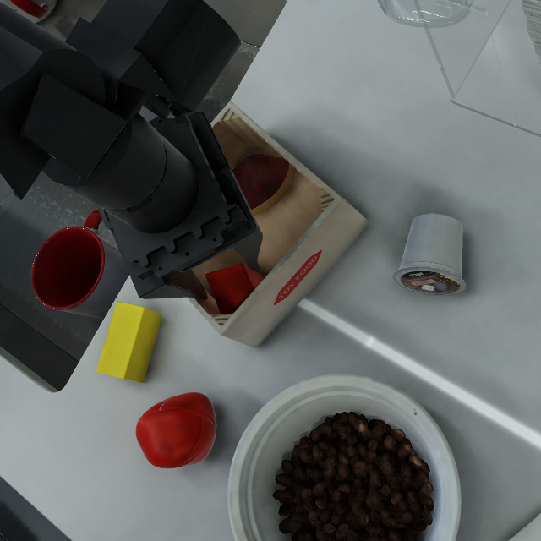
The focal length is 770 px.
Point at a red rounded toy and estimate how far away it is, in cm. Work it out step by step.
Pixel: (189, 426)
Edges: (137, 441), (216, 422)
Apparent size = sqrt((216 - 137)^2 + (441 - 422)^2) = 81 px
True size ≈ 6.0 cm
Distance from the camera = focal length * true size / apparent size = 770 * 6.0 / 81 = 57.0 cm
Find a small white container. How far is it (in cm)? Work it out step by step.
Pixel: (421, 264)
Edges: (429, 214), (429, 295)
Apparent size = 295 - 214 = 81 px
True size ≈ 5.9 cm
Distance from the camera = focal length * true size / apparent size = 770 * 5.9 / 81 = 56.1 cm
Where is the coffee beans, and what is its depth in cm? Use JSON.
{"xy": [325, 452], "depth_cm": 53.9}
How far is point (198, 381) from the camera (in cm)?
62.1
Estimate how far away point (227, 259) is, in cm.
63.4
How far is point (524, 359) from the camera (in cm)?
52.6
